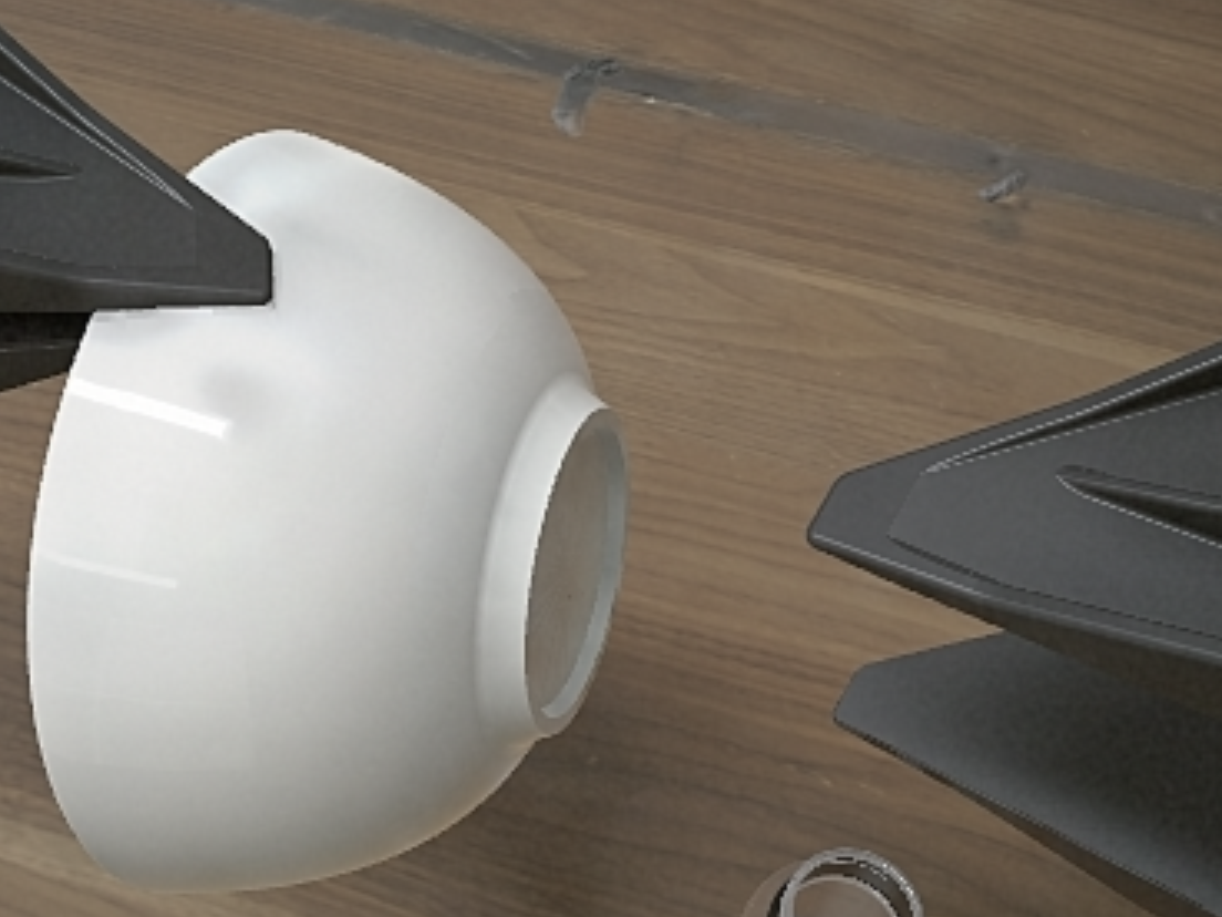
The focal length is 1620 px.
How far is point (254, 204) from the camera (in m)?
0.257
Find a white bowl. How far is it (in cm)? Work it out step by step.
Position in the image: (446, 573)
Edges: (241, 889), (417, 183)
Span in the image = sqrt((417 - 241)**2 + (889 - 183)**2) = 728 px
Physical span ~ 12.1 cm
Distance = focal length * physical span / span in the image = 1620 * 12.1 / 728 = 26.9 cm
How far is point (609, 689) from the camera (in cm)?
49.4
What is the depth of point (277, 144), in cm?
27.6
